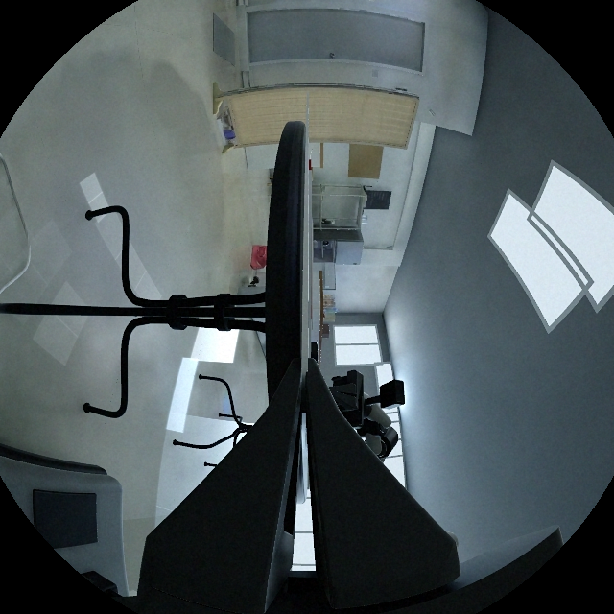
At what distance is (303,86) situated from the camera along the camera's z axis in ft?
3.950

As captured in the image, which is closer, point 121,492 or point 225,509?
point 225,509

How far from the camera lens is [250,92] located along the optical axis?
3.965ft

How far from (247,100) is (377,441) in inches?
80.99

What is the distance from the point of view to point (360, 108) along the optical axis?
4.397 ft

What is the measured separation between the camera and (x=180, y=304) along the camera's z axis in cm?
49.0

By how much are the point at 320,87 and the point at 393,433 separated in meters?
1.957

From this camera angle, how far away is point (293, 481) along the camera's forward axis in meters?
0.064

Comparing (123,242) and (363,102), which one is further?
(363,102)

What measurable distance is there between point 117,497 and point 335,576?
794 mm

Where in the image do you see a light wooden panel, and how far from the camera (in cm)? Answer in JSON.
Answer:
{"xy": [281, 105], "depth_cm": 133.0}

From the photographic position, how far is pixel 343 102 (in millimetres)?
1300

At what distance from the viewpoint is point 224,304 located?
471 millimetres

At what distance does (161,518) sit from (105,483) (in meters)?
0.684

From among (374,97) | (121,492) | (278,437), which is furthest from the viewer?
(374,97)

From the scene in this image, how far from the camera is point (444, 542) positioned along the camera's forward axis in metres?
0.018

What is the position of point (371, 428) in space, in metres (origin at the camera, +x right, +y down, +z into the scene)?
(0.127, 0.238, 0.422)

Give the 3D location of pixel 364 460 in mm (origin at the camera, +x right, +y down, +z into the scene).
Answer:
(11, 29, 39)
